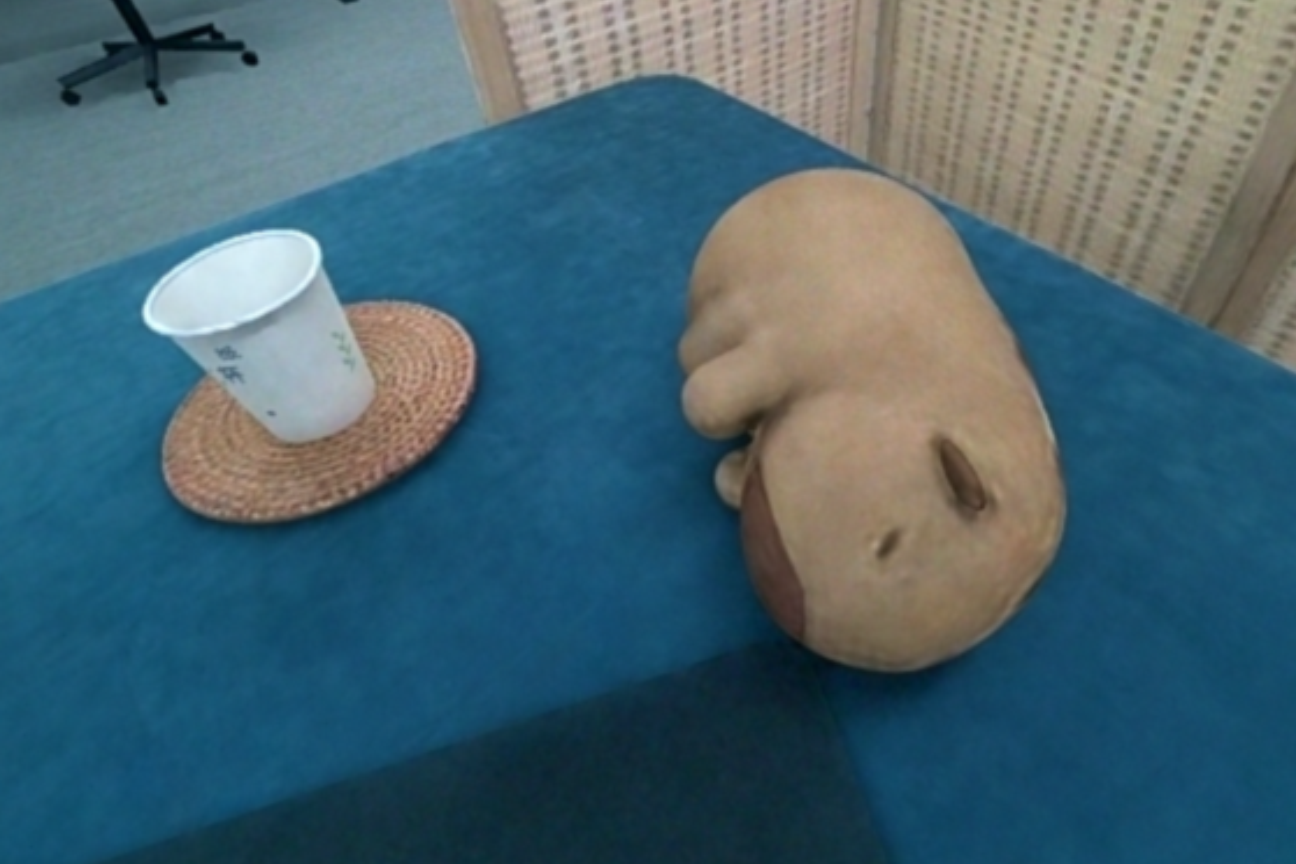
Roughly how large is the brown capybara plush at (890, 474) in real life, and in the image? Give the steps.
Real span ≈ 19.1 cm
Edges: (774, 181), (961, 652)
Span in the image = √((961 − 774)² + (652 − 181)²) = 507 px
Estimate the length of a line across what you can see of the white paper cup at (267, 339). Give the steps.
Real span ≈ 6.7 cm
Edges: (225, 388), (325, 273)
Span in the image = √((325 − 225)² + (388 − 273)²) = 152 px
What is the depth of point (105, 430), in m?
0.39
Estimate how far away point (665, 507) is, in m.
0.33
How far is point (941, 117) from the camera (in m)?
0.86
